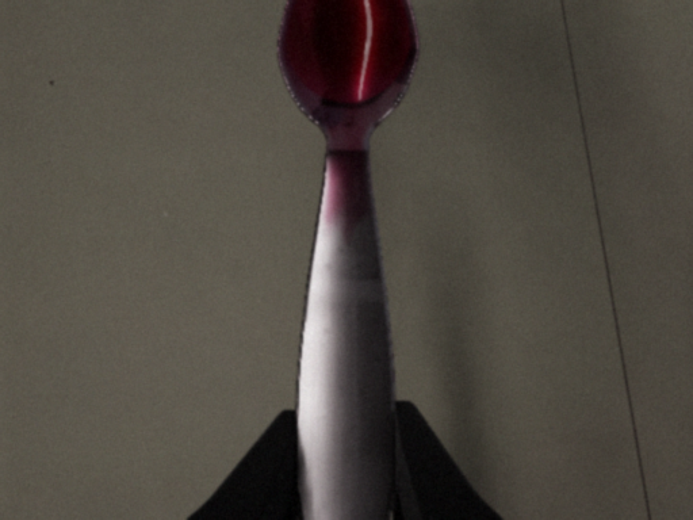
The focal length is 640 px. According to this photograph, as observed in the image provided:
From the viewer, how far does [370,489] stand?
0.326ft

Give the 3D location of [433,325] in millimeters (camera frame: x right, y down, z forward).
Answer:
(37, 28, 273)

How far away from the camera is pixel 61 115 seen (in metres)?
0.318

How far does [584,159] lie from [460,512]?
0.879ft

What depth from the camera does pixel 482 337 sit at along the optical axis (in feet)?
0.889

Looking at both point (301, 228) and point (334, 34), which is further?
point (301, 228)

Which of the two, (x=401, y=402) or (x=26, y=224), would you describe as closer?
(x=401, y=402)

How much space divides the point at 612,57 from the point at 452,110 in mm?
91

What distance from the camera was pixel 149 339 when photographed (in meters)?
0.271

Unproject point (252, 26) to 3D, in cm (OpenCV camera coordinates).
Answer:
(-5.0, -12.4, 34.2)

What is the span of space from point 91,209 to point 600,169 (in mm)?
239

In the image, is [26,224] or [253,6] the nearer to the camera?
[26,224]

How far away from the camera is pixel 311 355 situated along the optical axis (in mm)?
110

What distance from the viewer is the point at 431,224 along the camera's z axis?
0.293 meters

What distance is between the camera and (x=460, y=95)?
0.323 m

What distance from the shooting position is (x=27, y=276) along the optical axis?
283 mm

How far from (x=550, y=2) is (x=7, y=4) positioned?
0.294 metres

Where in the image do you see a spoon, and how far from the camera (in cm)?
(355,466), 10.1 cm
